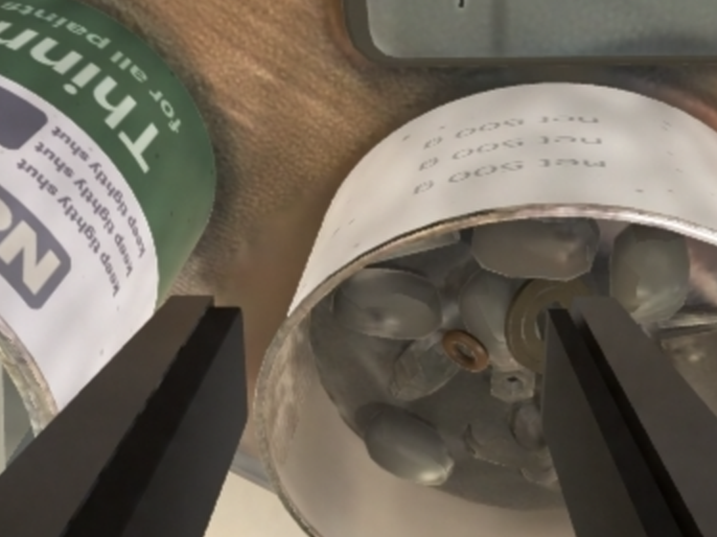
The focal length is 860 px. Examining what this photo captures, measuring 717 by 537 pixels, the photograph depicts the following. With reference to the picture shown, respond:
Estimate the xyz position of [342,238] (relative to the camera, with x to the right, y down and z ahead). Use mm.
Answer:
(-4, -7, 212)

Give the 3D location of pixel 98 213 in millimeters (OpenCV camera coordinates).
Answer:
(-59, -12, 200)

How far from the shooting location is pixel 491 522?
0.938ft

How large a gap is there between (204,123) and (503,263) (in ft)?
0.34

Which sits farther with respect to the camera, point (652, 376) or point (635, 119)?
point (635, 119)

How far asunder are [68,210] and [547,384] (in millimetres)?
139

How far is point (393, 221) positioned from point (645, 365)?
5.14 inches

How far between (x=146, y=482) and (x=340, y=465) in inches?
8.76

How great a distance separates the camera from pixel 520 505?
0.917 ft

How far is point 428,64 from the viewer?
223 millimetres

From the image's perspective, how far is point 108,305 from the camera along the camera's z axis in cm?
19.8

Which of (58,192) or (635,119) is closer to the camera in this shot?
(58,192)

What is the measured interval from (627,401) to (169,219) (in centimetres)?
18.5

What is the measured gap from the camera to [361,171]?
244 millimetres

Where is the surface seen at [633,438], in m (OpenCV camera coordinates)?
(0.020, 0.012, 0.060)

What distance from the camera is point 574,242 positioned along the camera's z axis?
20.6 cm

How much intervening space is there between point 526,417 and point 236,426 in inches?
7.18

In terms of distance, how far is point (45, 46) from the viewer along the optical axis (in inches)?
8.60

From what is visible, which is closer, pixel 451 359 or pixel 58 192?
pixel 58 192

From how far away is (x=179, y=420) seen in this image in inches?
2.40

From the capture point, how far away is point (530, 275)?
212mm

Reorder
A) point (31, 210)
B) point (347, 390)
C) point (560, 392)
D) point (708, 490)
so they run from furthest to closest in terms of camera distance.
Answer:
point (347, 390), point (31, 210), point (560, 392), point (708, 490)

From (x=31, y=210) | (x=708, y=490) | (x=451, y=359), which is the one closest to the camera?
(x=708, y=490)
